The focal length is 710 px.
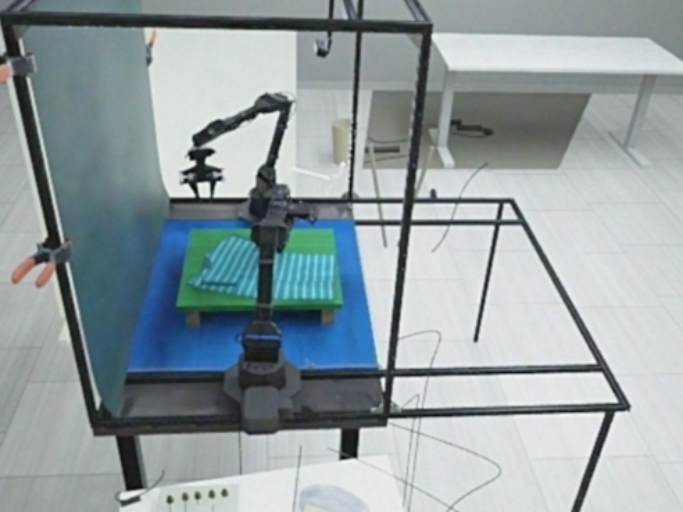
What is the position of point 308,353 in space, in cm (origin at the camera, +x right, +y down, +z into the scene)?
(-9.5, 28.4, 207.9)

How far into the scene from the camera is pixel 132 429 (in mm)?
1812

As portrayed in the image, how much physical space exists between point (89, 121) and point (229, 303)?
659 millimetres

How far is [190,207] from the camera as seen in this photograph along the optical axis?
109.38 inches

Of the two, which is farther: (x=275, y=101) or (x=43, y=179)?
(x=275, y=101)

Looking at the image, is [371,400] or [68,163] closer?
[68,163]

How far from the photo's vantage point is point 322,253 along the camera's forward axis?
92.97 inches

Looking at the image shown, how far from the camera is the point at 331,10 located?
184.9 centimetres

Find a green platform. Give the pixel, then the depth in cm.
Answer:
(190, 299), 211.9 cm

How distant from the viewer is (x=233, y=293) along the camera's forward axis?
7.022 feet

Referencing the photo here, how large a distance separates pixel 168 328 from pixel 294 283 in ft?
1.32

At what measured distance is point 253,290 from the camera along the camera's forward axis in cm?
215.3

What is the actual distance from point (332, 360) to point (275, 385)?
0.799 feet

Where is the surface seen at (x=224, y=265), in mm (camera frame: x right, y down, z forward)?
(-372, 31, 2267)

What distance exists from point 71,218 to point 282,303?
0.72 m

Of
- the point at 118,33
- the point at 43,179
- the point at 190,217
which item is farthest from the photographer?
the point at 190,217

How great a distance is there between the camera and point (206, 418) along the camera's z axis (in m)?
1.82

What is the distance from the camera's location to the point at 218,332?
2144 millimetres
